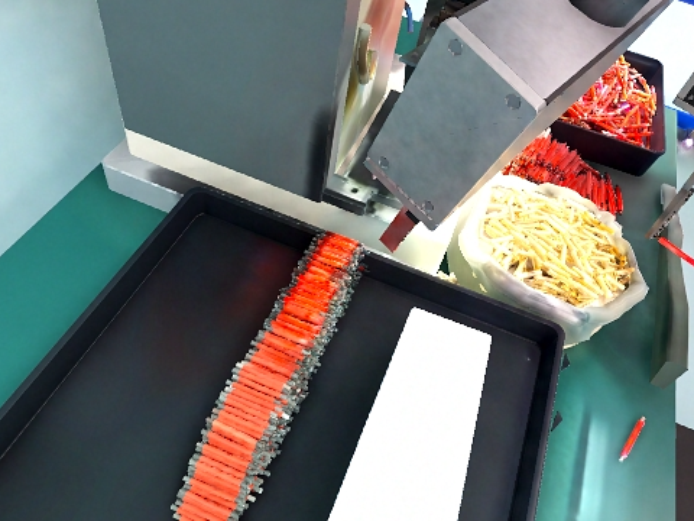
What's the range from the camera to pixel column 288, row 400 (inches)? Roughly is fine. Format: JSON
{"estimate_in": 15}
I need to know which of the long white block located at column 431, row 456 and pixel column 94, row 316 is farther from the camera. Format: JSON
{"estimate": "pixel column 94, row 316"}
Quick sanity check: pixel column 310, row 18 more than 30 in out from the camera? Format: JSON
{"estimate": false}
Camera-to-pixel column 122, row 363 range (inches)? Roughly is fine. Format: JSON
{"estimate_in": 17}
how far away is pixel column 602, row 52 from the camera in this shot
Give it in inches. Roughly is fine. Format: JSON
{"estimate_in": 8}
How far into the scene is pixel column 91, row 404, counting from the camera (inches)? Roughly is fine. Format: JSON
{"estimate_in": 16}
